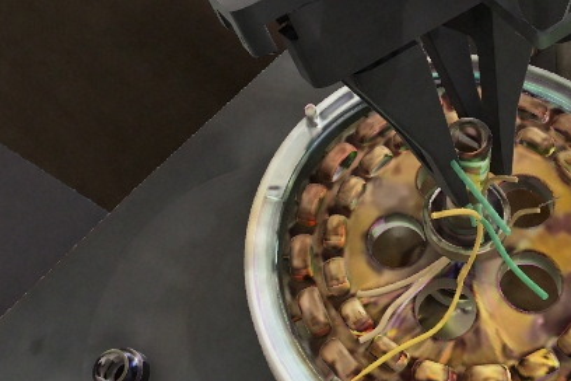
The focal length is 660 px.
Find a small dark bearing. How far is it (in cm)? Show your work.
Location: (132, 357)
Opposite edges: (92, 374), (149, 374)
Apparent size = 149 − 92 = 57 px
True size ≈ 2.7 cm
Depth = focal length × true size ÷ apparent size = 660 × 2.7 ÷ 57 = 31.3 cm
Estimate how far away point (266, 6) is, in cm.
15.9
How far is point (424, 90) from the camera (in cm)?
18.5
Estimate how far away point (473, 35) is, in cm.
19.7
